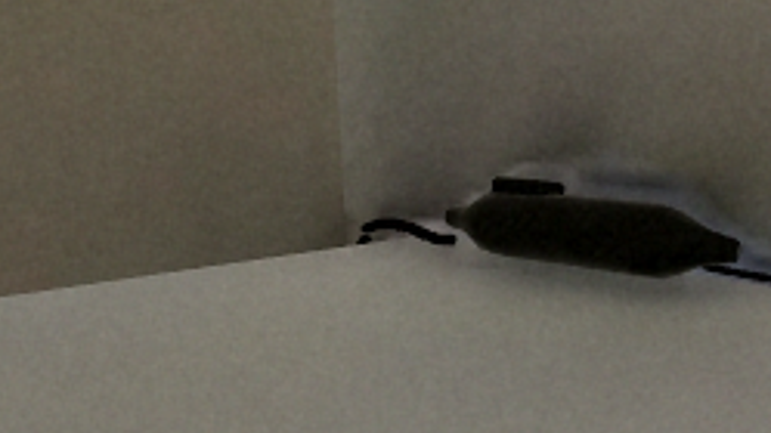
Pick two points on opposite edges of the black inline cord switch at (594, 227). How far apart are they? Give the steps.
Actual size ~ 1.6 cm
Edge pixels: (588, 268), (599, 198)
Size in the image = sqrt((599 - 588)**2 + (268 - 198)**2) = 71 px
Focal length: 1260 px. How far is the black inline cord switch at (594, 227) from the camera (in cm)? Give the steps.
Distance from the camera = focal length * actual size / size in the image = 1260 * 1.6 / 71 = 28.4 cm
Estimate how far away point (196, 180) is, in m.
0.351
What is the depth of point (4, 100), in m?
0.317
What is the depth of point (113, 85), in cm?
33.4
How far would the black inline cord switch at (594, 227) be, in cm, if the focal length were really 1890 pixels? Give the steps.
Distance from the camera = focal length * actual size / size in the image = 1890 * 1.6 / 71 = 42.6 cm
